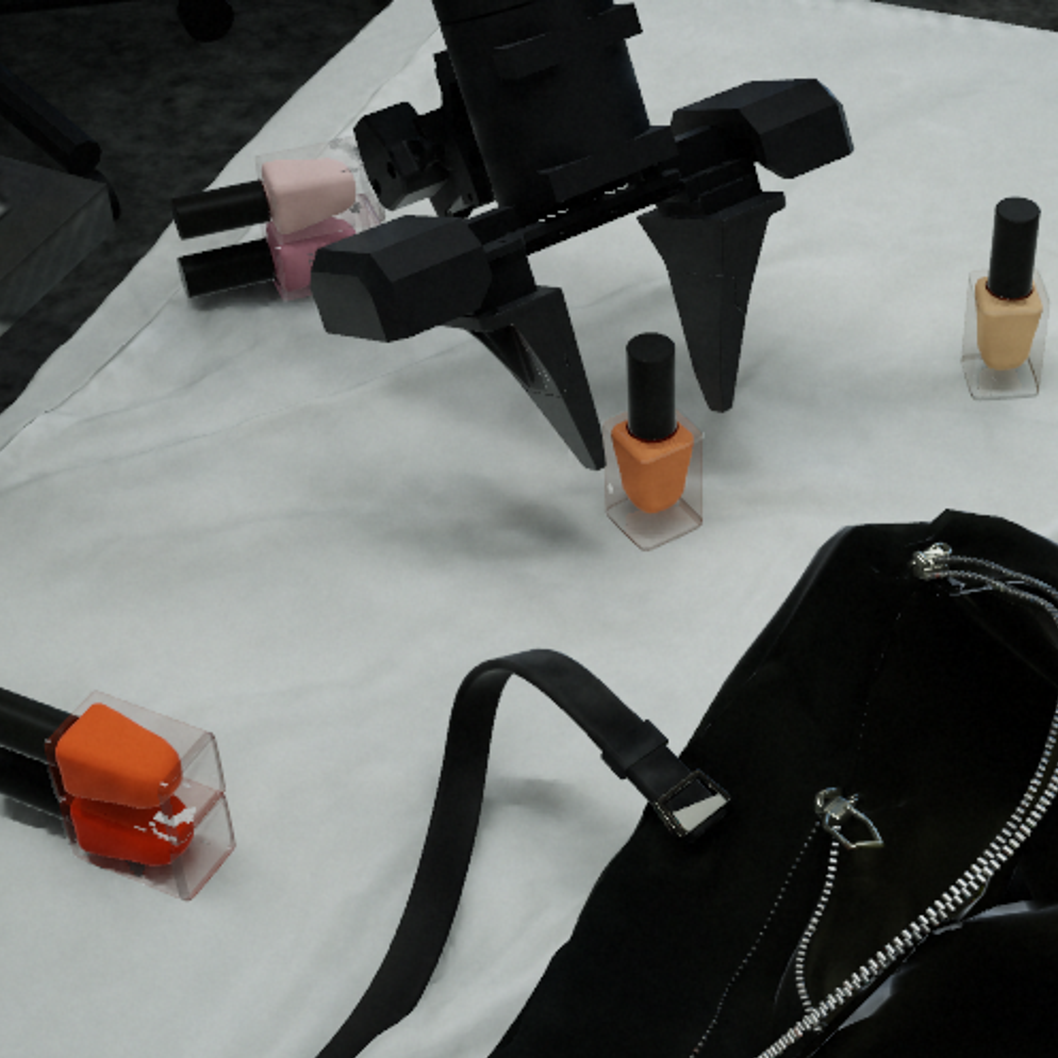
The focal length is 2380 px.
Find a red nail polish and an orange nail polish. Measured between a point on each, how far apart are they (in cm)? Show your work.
Red nail polish: at (120, 852), depth ≈ 73.1 cm
Orange nail polish: at (88, 769), depth ≈ 70.8 cm
Difference across the image ≈ 2.7 cm
Depth difference = 73.1 − 70.8 = 2.3 cm
Straight-line distance = √(difference across the image² + depth difference²) = √(2.7² + 2.3²) = 3.5 cm
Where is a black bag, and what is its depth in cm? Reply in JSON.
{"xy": [778, 910], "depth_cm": 67.2}
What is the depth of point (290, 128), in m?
1.05
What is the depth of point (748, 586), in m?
0.84
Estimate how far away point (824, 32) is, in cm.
111.6
